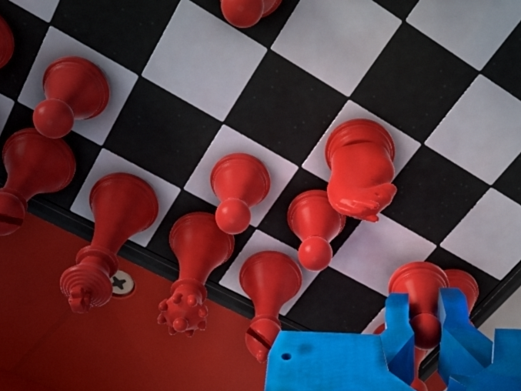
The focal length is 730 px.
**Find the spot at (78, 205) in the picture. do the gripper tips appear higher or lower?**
Lower

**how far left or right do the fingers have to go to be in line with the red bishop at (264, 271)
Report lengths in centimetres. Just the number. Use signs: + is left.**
2.7

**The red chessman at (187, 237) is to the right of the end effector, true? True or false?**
False

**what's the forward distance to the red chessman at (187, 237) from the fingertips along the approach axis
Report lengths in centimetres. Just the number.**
1.7

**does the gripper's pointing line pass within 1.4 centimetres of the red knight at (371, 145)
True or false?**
False

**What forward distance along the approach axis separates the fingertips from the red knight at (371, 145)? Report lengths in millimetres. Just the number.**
17

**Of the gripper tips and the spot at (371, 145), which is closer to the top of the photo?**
The spot at (371, 145)

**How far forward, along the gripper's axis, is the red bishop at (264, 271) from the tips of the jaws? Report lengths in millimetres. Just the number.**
19

